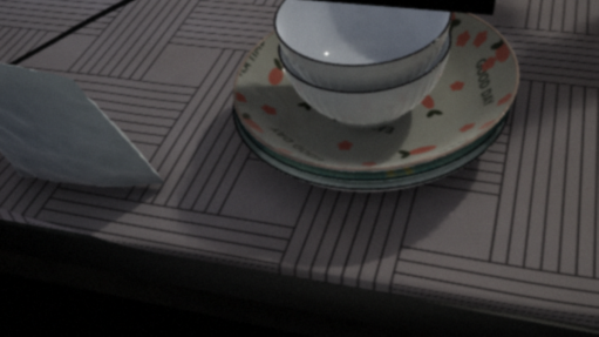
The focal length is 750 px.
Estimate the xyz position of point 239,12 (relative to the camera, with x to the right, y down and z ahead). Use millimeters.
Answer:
(-56, -147, 709)

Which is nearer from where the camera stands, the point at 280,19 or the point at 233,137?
the point at 280,19

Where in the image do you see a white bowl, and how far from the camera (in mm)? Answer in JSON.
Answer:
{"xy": [393, 106], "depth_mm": 478}

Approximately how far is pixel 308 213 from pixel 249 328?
0.085 meters

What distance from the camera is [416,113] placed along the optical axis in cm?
52.9

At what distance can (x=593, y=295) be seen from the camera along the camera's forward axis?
0.436 meters

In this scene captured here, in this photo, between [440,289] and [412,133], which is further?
[412,133]

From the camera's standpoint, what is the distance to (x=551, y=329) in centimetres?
43.5

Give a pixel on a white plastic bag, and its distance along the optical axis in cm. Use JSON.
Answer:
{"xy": [46, 126], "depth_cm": 46.2}

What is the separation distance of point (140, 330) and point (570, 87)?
1.224ft

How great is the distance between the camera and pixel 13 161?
52.4 cm

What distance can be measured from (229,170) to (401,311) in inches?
6.41

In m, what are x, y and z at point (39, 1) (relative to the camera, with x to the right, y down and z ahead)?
(-0.262, -0.168, 0.758)

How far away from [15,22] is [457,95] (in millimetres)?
444

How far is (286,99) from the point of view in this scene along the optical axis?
556 millimetres

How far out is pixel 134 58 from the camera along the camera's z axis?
664 mm

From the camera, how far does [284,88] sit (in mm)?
563

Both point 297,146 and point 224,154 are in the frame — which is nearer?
point 297,146

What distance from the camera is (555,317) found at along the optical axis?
434 mm
